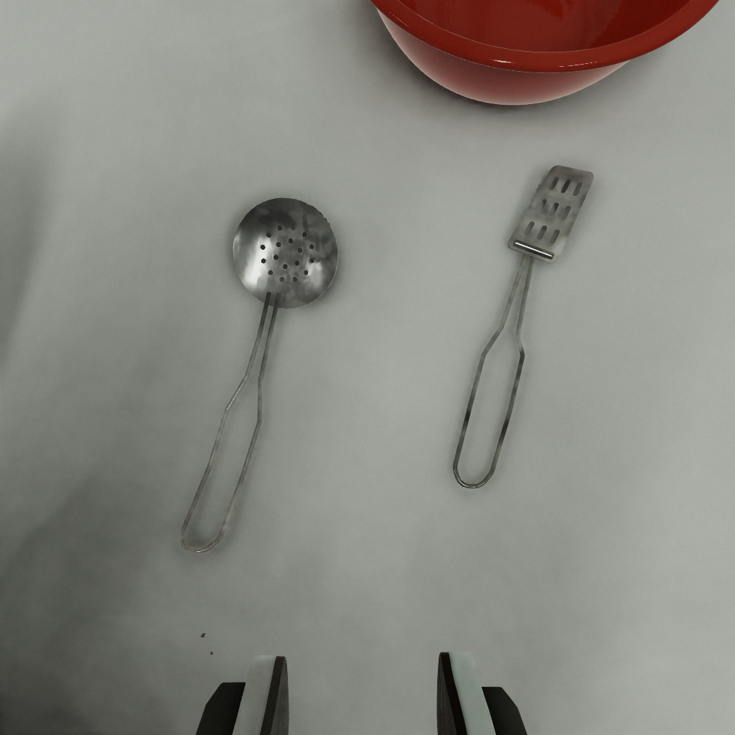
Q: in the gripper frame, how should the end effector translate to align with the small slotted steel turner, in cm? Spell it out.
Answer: right seven centimetres, up nine centimetres
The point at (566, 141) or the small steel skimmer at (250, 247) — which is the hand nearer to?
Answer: the small steel skimmer
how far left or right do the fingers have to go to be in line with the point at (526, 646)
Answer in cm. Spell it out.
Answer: right six centimetres
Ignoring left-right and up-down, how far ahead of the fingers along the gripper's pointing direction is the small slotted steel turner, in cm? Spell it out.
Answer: sixteen centimetres
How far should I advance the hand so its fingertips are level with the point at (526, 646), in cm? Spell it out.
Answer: eight centimetres
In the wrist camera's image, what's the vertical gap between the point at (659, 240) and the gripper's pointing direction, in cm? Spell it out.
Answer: up nine centimetres
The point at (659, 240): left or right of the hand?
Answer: right
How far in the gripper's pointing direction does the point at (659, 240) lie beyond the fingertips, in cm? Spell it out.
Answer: sixteen centimetres
